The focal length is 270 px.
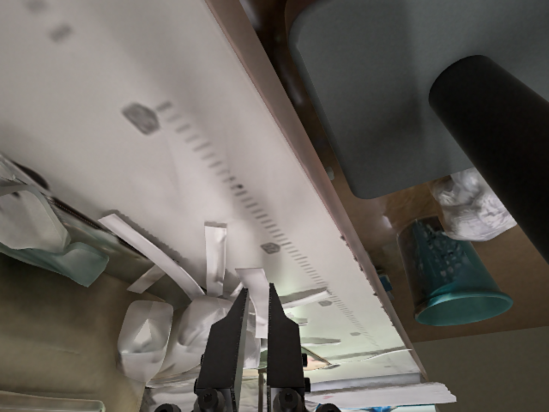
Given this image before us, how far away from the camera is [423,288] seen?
3.836ft

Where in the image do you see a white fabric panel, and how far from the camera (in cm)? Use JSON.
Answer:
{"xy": [386, 399], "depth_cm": 61.7}

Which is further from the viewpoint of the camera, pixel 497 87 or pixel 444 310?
pixel 444 310

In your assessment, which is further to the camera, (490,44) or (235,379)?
(490,44)

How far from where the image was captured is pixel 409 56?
1.751ft

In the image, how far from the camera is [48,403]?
119 mm

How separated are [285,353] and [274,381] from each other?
1.1cm

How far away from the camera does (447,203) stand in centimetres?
103.6

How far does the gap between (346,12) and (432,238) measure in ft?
3.586

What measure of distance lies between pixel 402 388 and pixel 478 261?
3.068 feet

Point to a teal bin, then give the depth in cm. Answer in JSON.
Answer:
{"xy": [436, 261], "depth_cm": 117.9}

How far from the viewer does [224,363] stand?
0.328 ft

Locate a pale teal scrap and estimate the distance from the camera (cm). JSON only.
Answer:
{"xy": [69, 264], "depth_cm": 14.7}

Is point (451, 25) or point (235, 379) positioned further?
point (451, 25)

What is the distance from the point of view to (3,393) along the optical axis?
0.108m

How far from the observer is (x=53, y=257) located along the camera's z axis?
14.4 centimetres

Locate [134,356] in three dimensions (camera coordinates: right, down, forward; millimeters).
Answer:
(-83, 89, 160)

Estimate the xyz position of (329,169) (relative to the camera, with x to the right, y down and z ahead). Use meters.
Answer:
(0.220, -0.145, 1.076)

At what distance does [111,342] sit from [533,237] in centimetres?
49.1

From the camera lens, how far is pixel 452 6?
18.61 inches
